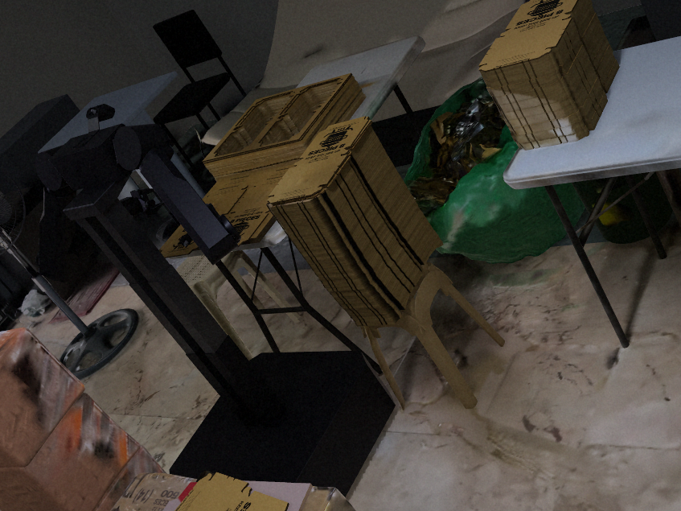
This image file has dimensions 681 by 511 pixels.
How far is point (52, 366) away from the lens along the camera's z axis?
2.682 m

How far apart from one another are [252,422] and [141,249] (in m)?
0.743

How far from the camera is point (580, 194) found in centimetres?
329.0

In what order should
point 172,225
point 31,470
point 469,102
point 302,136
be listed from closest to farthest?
point 31,470 < point 302,136 < point 469,102 < point 172,225

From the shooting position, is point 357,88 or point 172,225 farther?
point 172,225

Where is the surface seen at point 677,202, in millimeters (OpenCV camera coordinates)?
(1111, -175, 3156)

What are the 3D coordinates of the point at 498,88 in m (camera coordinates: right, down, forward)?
(0.420, -0.443, 2.551)

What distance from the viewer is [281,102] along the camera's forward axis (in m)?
3.779

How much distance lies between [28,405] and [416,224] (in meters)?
1.258

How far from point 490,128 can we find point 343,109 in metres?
0.532

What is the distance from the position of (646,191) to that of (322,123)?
1126 millimetres

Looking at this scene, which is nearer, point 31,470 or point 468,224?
point 31,470

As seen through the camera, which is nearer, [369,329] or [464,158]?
[369,329]

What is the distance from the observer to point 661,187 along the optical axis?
3.255m

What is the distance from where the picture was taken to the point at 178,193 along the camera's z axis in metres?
2.558

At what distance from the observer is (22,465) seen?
2573mm

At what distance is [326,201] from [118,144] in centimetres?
59.3

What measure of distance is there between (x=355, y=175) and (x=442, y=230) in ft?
2.037

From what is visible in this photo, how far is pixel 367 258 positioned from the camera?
281.6 centimetres

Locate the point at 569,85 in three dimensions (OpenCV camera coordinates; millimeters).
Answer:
(593, -439, 2489)

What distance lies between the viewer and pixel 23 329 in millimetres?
2634

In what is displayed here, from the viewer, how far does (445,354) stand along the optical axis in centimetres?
303.3

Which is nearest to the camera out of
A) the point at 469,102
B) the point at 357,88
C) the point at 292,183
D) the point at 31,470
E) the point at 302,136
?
the point at 31,470
